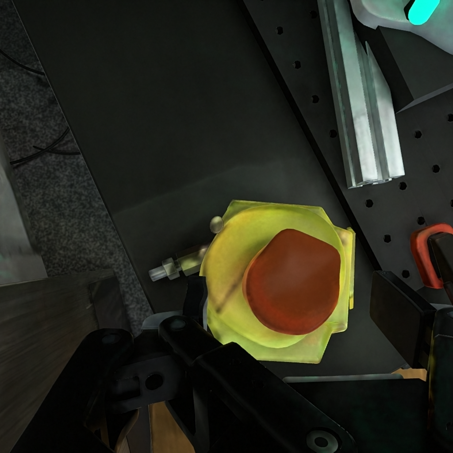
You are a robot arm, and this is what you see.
* **the clamp offset left or right of the fingertips:** right: 10 cm
* **lateral correction for the surface at (381, 9):** right
* **remaining stroke from the jaw tips to the clamp:** 7 cm
* **the surface at (381, 9) along-axis offset from the fingertips:** 8 cm
* **three-part end effector move to the surface at (232, 123):** left: 2 cm, up: 7 cm, forward: 12 cm
* **finger-to-surface at (252, 36) gap:** 18 cm
